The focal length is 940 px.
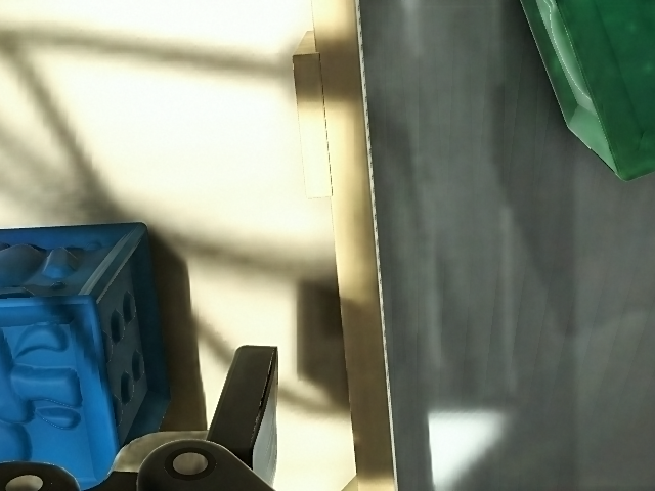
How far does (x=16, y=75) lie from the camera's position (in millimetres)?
236

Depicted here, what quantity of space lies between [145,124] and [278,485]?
11.0 centimetres

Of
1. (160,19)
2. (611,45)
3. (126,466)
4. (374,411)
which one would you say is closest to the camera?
(126,466)

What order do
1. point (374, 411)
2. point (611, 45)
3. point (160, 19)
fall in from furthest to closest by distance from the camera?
point (160, 19) > point (374, 411) > point (611, 45)

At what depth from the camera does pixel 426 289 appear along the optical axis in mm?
256

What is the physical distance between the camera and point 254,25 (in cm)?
23.0

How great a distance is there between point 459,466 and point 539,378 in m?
0.036

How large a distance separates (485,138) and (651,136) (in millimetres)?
59

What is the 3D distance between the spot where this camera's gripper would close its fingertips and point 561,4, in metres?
0.071

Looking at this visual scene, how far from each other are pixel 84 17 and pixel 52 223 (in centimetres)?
5.5

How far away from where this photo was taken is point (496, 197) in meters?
0.247

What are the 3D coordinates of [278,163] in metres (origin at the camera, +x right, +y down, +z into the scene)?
(-0.012, -0.021, 0.241)

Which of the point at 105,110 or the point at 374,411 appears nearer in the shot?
the point at 374,411

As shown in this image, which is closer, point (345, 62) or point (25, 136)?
point (345, 62)

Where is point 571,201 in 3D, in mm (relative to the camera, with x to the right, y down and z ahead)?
(64, -12, 247)

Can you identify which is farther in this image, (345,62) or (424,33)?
(424,33)

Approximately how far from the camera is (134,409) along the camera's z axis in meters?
0.240

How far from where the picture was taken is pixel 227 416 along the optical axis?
129 mm

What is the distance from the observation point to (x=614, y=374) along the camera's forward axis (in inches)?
10.31

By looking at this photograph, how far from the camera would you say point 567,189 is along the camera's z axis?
0.806ft

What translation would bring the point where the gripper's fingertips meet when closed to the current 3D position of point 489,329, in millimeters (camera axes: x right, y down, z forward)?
(10, 0, 90)

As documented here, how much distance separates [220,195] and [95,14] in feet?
0.179

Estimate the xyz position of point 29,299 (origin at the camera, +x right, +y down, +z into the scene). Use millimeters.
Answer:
(-63, 11, 197)

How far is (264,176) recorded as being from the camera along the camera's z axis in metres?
0.242

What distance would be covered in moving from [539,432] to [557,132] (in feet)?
0.285

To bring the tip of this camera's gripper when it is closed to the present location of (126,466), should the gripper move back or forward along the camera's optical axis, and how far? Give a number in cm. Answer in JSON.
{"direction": "back", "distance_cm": 4.7}

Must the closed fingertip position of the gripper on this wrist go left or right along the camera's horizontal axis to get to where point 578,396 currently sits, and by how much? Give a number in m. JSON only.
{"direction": "right", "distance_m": 0.036}
